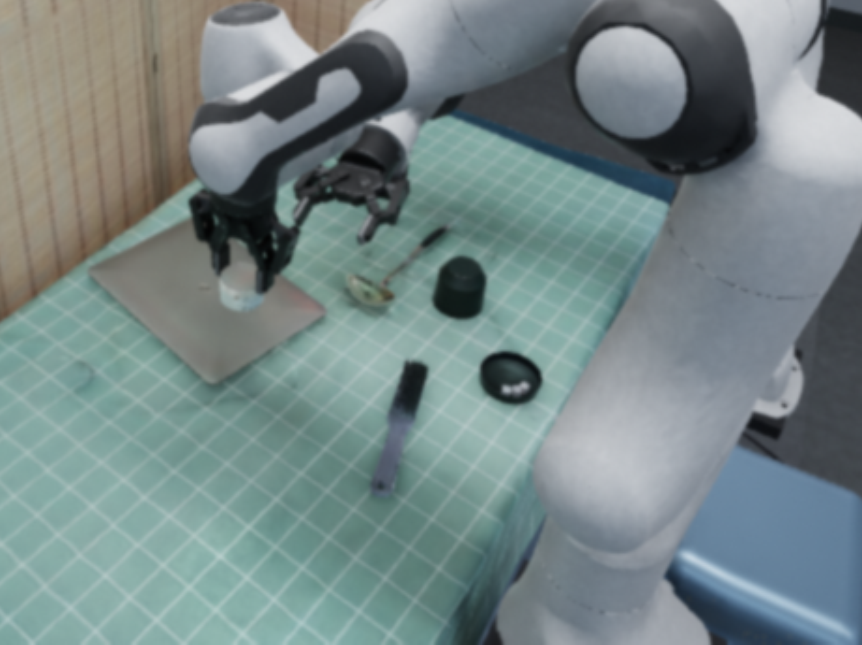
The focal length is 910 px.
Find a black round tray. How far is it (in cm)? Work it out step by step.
Pixel: (505, 361)
Edge pixels: (479, 377), (542, 377)
Span in the image = 542 − 479 = 63 px
True span ≈ 8.6 cm
Distance from the camera = focal length × true span ÷ span in the image = 910 × 8.6 ÷ 63 = 124.2 cm
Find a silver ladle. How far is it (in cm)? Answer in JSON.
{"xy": [367, 292], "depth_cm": 129.0}
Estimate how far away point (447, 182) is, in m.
1.610
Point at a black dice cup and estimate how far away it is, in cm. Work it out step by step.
Pixel: (466, 292)
Edge pixels: (453, 317), (468, 258)
Span in the image = √((468 − 453)² + (317 − 258)²) = 61 px
True span ≈ 8.9 cm
Distance from the camera = focal length × true span ÷ span in the image = 910 × 8.9 ÷ 61 = 132.8 cm
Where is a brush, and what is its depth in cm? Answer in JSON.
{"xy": [402, 408], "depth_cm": 115.5}
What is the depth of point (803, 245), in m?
0.551
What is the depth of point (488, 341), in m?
1.293
